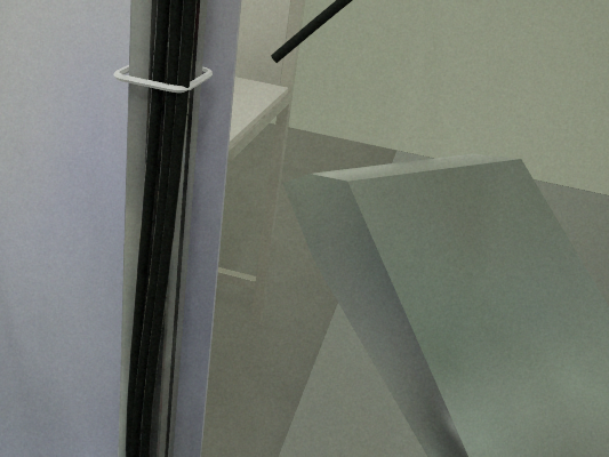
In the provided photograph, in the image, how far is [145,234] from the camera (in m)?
0.396

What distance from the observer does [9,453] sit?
57.8 centimetres

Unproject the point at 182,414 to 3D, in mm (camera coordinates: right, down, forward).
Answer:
(-90, 136, 516)

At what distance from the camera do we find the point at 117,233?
0.464 metres

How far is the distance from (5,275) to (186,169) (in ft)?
0.624

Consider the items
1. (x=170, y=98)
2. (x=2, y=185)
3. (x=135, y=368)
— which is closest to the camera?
(x=170, y=98)

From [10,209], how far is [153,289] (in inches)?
5.44

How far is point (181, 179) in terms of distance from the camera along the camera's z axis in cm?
39.3

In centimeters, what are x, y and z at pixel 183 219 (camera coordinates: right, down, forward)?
(-7.2, -0.5, 41.6)

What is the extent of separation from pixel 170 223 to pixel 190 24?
0.358 feet

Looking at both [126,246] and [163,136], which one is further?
[126,246]

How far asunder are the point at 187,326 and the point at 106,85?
169 mm

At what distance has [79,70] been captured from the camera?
422 mm

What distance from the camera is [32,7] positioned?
0.412 meters

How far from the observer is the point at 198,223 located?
17.57 inches

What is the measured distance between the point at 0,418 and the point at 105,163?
0.257 metres

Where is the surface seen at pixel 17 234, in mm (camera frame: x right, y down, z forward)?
(-198, 4, 483)

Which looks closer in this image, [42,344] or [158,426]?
[158,426]

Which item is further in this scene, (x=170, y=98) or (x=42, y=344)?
(x=42, y=344)

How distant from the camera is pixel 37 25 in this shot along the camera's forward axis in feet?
1.365

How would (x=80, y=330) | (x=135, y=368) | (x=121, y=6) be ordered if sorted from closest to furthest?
(x=121, y=6)
(x=135, y=368)
(x=80, y=330)

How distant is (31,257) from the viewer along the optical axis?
0.489 meters

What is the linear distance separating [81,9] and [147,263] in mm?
151
